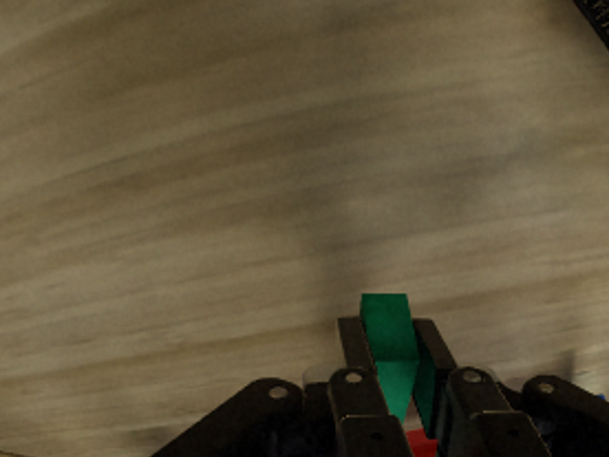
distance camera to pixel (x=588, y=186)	19.5 cm.
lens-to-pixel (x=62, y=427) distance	28.7 cm.
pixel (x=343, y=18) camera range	15.8 cm.
